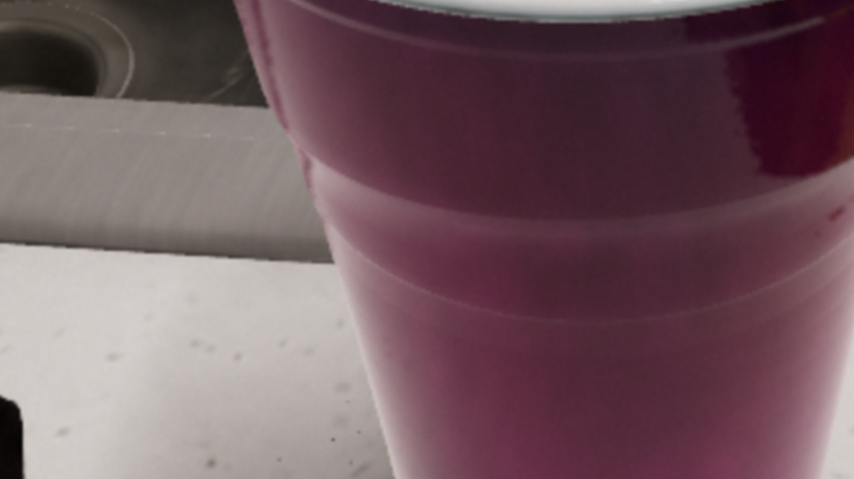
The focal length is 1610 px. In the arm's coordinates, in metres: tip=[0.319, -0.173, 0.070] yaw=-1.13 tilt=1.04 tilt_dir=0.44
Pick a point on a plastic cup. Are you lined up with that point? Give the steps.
Plastic cup: at (652, 102)
Spot straight below the gripper: below the image
Error right in the image ≈ 0.005 m
Error up in the image ≈ 0.027 m
Image right, in the arm's axes = (cos(yaw), sin(yaw)) = (cos(-1.13), sin(-1.13)) = (0.427, -0.904)
Image up, in the arm's axes = (-sin(yaw), cos(yaw)) = (0.904, 0.427)
Move = error right × image right + error up × image up = 0.005 × (0.427, -0.904) + 0.027 × (0.904, 0.427) = (0.027, 0.007) m
Target = tip + move = (0.319, -0.173) + (0.027, 0.007) = (0.346, -0.166) m
Length of the move = √(0.027² + 0.007²) = 0.028 m
Lined up (within 0.02 m)? 0.028 ≥ 0.02, so no
